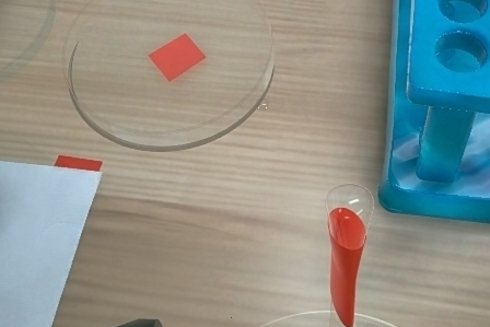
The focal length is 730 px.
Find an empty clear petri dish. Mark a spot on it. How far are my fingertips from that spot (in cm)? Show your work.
Where the fingertips would meet: at (334, 308), depth: about 12.1 cm
Empty clear petri dish: at (142, 78), depth: about 33.4 cm
Forward = object depth - fingertip depth = 33.4 - 12.1 = 21.3 cm
Right of the fingertips: about -8.2 cm
Down from the fingertips: about -3.5 cm
Straight-line distance = sqrt(forward^2 + right^2 + down^2) = sqrt(21.3^2 + (-8.2)^2 + (-3.5)^2) = 23.1 cm
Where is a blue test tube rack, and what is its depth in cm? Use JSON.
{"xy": [455, 35], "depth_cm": 26.0}
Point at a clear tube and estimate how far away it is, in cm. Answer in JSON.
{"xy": [354, 217], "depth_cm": 14.9}
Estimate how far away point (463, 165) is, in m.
0.29
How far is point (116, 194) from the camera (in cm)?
30.3
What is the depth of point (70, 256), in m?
0.29
